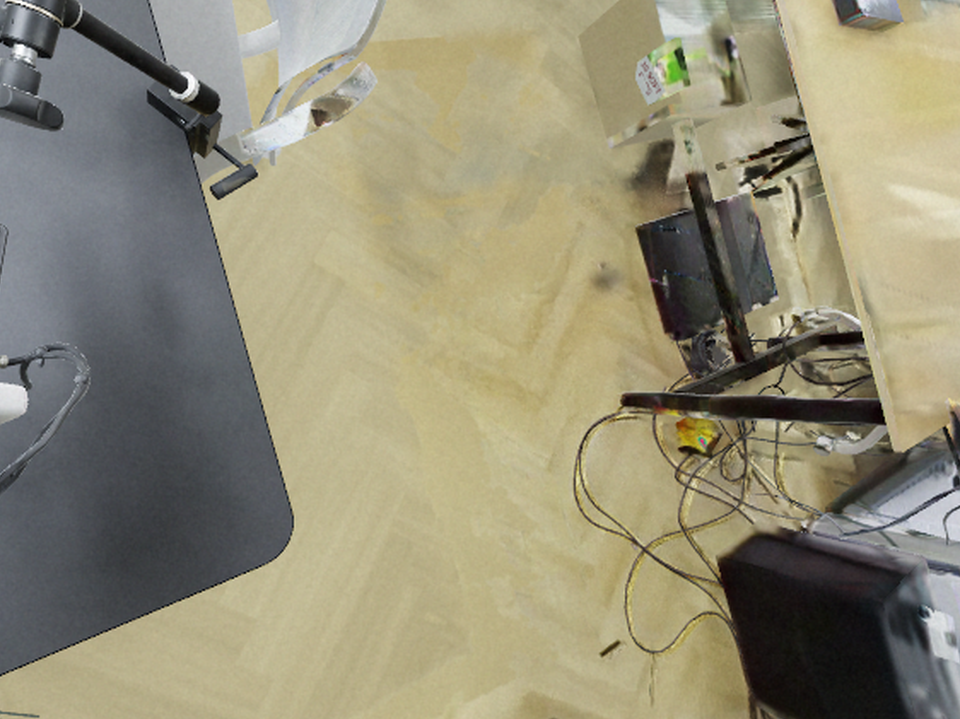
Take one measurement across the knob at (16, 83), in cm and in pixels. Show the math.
Real size ~ 4.8 cm
Edges: (4, 117), (25, 61)
Apparent size = sqrt((25 - 4)**2 + (117 - 61)**2) = 60 px
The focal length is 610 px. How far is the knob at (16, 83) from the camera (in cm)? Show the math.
Distance = focal length * real size / apparent size = 610 * 4.8 / 60 = 48.8 cm
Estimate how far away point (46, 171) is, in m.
0.672
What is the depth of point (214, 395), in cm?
71.5
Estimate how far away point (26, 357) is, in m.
0.467
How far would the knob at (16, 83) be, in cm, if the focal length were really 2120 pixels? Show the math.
Distance = focal length * real size / apparent size = 2120 * 4.8 / 60 = 169.6 cm
